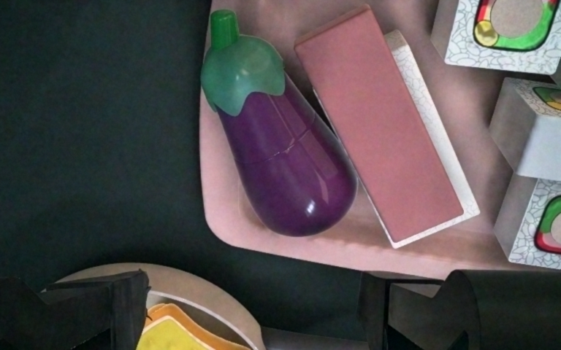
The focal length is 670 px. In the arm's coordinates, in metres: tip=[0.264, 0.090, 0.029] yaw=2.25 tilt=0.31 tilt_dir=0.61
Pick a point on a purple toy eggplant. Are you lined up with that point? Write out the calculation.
Purple toy eggplant: pixel (272, 136)
Going straight down, the gripper lands at: (262, 206)
Error right in the picture ≈ 0.003 m
Error up in the picture ≈ 0.026 m
Picture right, in the arm's axes = (cos(yaw), sin(yaw)) = (cos(2.25), sin(2.25)) = (-0.628, 0.778)
Picture up, in the arm's axes = (-sin(yaw), cos(yaw)) = (-0.778, -0.628)
Move = error right × picture right + error up × picture up = 0.003 × (-0.628, 0.778) + 0.026 × (-0.778, -0.628) = (-0.022, -0.014) m
Target = tip + move = (0.264, 0.090) + (-0.022, -0.014) = (0.242, 0.076) m
Distance to move = √((-0.022)² + (-0.014)²) = 0.026 m
Lined up (within 0.02 m)? 0.026 ≥ 0.02, so no
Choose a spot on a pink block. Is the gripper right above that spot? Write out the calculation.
Pink block: pixel (344, 74)
Going straight down, the gripper lands at: (262, 206)
Error right in the picture ≈ 0.025 m
Error up in the picture ≈ 0.045 m
Picture right, in the arm's axes = (cos(yaw), sin(yaw)) = (cos(2.25), sin(2.25)) = (-0.628, 0.778)
Picture up, in the arm's axes = (-sin(yaw), cos(yaw)) = (-0.778, -0.628)
Move = error right × picture right + error up × picture up = 0.025 × (-0.628, 0.778) + 0.045 × (-0.778, -0.628) = (-0.051, -0.009) m
Target = tip + move = (0.264, 0.090) + (-0.051, -0.009) = (0.213, 0.081) m
Distance to move = √((-0.051)² + (-0.009)²) = 0.052 m
Lined up (within 0.02 m)? 0.052 ≥ 0.02, so no
